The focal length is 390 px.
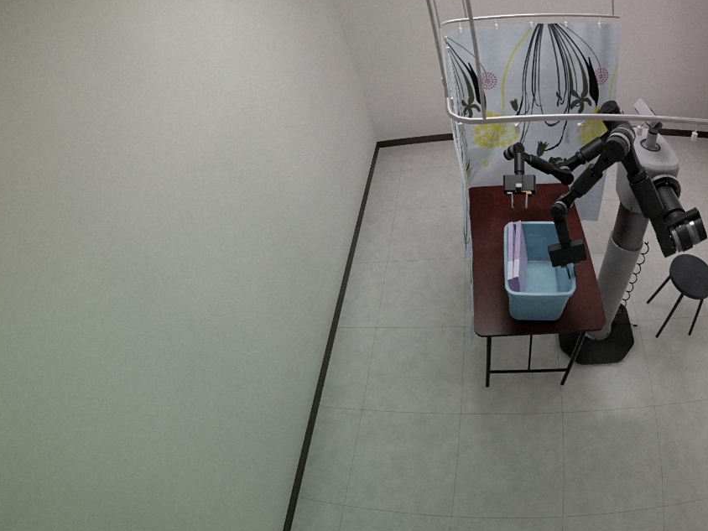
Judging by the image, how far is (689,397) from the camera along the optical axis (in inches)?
63.84

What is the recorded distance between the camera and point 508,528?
5.130 feet

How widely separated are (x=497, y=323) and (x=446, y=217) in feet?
5.612

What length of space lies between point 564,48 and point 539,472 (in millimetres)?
2142

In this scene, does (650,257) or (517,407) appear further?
(650,257)

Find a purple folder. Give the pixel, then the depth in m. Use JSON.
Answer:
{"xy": [521, 278], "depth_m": 1.497}

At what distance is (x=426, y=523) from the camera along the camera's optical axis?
1.706 metres

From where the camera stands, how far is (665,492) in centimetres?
135.4

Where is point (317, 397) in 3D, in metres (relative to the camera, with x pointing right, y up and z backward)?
(-0.230, -0.827, -2.349)

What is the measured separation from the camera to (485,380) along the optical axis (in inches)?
85.25

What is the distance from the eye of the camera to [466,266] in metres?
2.772

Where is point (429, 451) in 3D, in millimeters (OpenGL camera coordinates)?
(422, -1036, -1979)

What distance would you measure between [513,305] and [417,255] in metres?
1.518

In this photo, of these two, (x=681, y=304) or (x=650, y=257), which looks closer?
(x=681, y=304)

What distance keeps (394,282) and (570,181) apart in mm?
1492

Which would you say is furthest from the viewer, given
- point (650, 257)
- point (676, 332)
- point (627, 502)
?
point (650, 257)

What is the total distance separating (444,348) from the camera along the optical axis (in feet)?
7.842

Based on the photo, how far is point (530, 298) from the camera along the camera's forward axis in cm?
138.1
